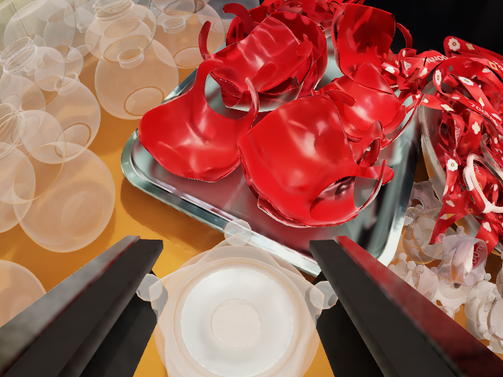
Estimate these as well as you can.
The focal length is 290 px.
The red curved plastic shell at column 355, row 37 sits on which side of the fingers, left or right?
Right
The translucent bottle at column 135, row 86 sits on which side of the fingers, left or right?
Left
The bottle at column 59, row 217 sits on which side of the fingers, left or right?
Left
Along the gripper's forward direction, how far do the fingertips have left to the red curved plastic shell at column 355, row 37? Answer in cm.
Roughly 22.4cm
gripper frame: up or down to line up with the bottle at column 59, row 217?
Down
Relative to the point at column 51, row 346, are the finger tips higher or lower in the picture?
Higher
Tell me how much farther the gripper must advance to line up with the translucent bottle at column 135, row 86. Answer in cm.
Roughly 19.3cm
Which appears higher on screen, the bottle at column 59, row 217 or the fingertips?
The bottle at column 59, row 217
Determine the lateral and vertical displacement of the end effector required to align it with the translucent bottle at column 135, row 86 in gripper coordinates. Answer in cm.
10.5cm left, 9.9cm up
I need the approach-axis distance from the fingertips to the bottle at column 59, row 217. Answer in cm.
Roughly 10.1cm
